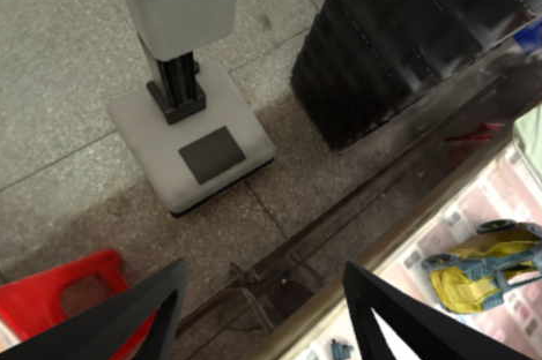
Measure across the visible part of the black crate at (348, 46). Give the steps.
True size ≈ 43.4 cm
Edge pixels: (321, 9), (404, 107)
Size in pixels = √((404 - 321)² + (107 - 9)²) = 128 px
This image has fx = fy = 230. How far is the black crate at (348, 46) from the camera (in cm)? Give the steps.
Distance from the camera = focal length × true size / size in pixels = 230 × 43.4 / 128 = 78.0 cm
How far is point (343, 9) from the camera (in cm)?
72.1
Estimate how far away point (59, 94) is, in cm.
97.7
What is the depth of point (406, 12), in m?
0.595
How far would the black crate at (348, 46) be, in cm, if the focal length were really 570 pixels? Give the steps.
Distance from the camera = focal length × true size / size in pixels = 570 × 43.4 / 128 = 193.3 cm
